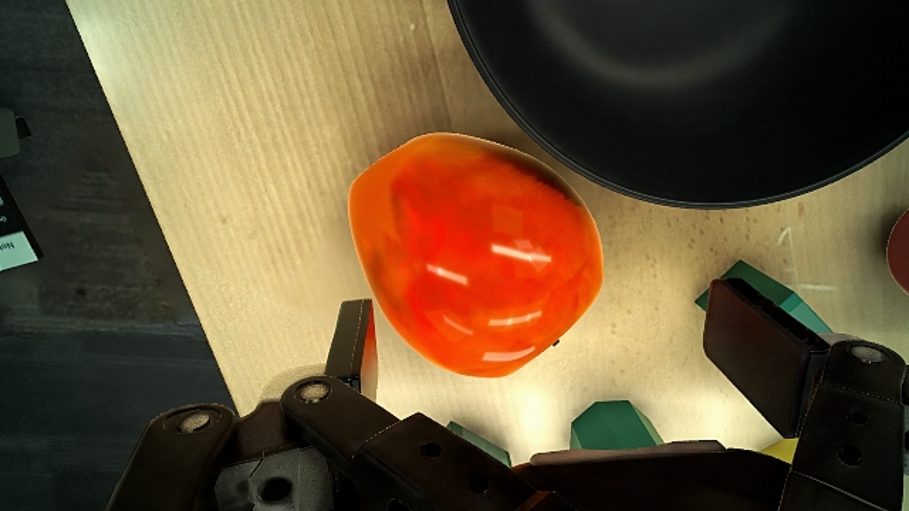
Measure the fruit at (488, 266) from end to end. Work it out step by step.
Physical span: about 8.0 cm
Endpoints: (408, 142), (543, 351)
Span in pixels = sqrt((543 - 408)^2 + (351 - 142)^2) = 249 px
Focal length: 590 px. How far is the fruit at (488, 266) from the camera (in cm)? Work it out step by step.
Depth = focal length * physical span / span in pixels = 590 * 8.0 / 249 = 19.0 cm
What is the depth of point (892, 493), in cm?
7.3
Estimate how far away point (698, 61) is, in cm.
22.4
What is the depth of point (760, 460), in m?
0.087
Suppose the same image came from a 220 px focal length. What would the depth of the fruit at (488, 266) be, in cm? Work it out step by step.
Depth = focal length * physical span / span in pixels = 220 * 8.0 / 249 = 7.1 cm
